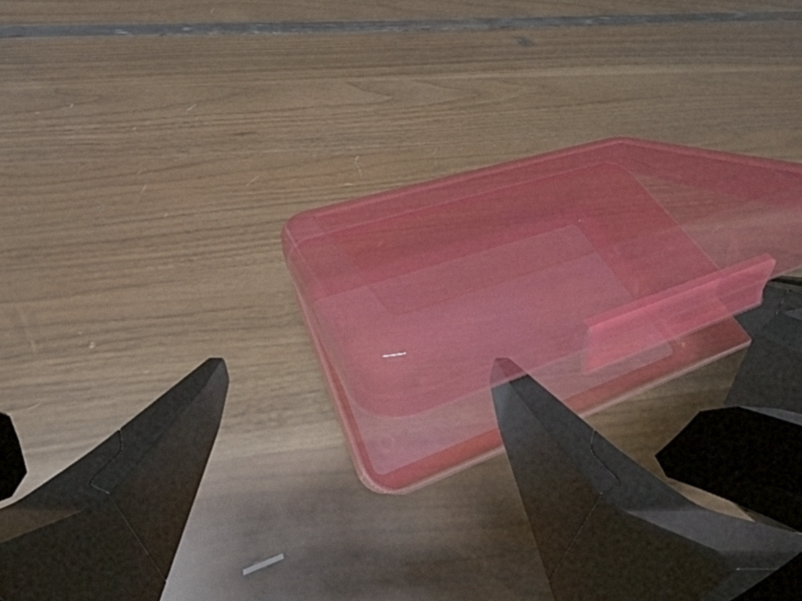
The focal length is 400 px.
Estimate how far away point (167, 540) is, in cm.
9.5
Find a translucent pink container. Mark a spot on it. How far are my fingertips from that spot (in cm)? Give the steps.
Where the fingertips would meet: pixel (359, 371), depth ≈ 12.5 cm
Translucent pink container: pixel (475, 306), depth ≈ 10.2 cm
Ahead = object depth − fingertip depth = 10.2 − 12.5 = -2.3 cm
Right of the fingertips ≈ 3.0 cm
Down from the fingertips ≈ -1.9 cm
Distance = √(ahead² + right² + down²) = √((-2.3)² + 3.0² + (-1.9)²) = 4.2 cm
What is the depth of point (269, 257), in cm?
23.9
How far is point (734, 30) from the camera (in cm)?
40.6
